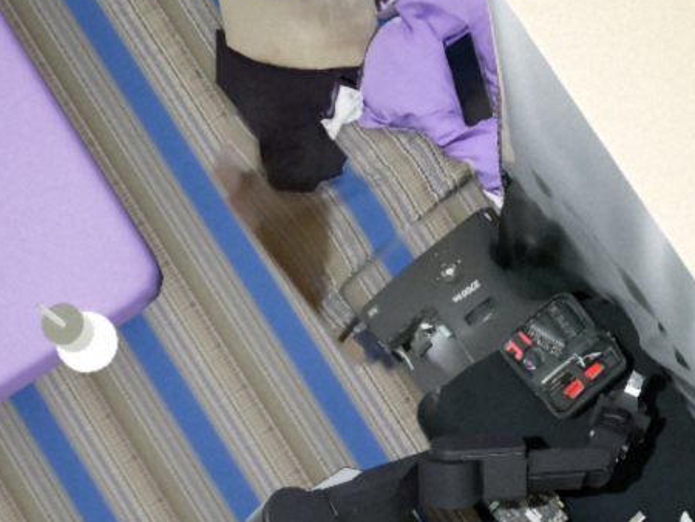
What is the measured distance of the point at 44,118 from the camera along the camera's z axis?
15.741ft

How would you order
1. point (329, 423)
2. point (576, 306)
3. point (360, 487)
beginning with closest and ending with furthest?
point (360, 487)
point (576, 306)
point (329, 423)

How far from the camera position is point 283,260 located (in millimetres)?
4860

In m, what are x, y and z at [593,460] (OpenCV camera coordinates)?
(0.435, 0.353, 4.246)

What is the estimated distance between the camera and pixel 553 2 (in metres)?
3.052

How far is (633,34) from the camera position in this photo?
119.43 inches

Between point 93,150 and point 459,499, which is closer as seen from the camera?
point 459,499

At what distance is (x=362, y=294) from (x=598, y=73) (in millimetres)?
1850

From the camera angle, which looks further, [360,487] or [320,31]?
[320,31]

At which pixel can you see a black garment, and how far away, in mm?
[283, 91], 4907 mm

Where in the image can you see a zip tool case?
[604,351]

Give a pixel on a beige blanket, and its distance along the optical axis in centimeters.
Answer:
[317,33], 487.0 centimeters

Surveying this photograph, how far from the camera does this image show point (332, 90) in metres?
4.906

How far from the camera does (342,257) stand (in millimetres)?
4849

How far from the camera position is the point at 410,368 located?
478.0 centimetres

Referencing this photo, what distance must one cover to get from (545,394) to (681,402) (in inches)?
9.96

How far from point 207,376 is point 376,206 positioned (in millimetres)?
481

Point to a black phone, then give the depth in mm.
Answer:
[478,104], 4800 mm

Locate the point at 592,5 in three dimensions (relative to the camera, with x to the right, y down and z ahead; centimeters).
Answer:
(30.9, -32.3, 304.6)

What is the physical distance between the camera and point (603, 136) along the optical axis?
3014 millimetres

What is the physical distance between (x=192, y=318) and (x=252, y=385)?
0.184 metres
